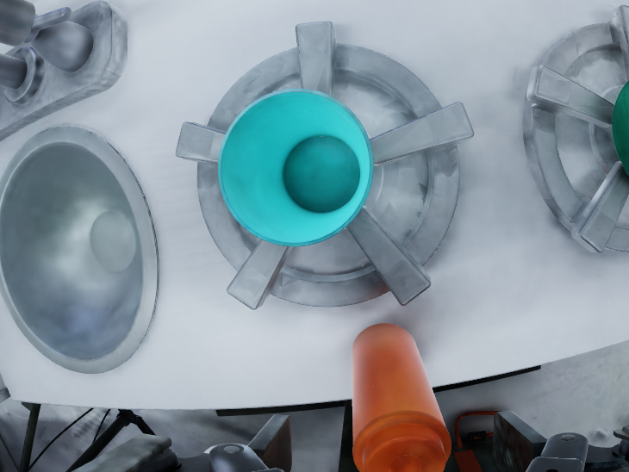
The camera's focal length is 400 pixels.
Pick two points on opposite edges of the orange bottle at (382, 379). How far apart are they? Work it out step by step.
True size ≈ 3.3 cm
Edge pixels: (351, 385), (426, 372)
Size in pixels = √((426 − 351)² + (385 − 372)²) = 76 px
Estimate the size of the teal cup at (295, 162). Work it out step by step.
True size ≈ 4.9 cm
Edge pixels: (295, 88), (295, 246)
Size in pixels = 246 − 88 = 158 px
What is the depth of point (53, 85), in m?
0.176
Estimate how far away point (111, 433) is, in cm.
57.8
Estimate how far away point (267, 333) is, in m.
0.209
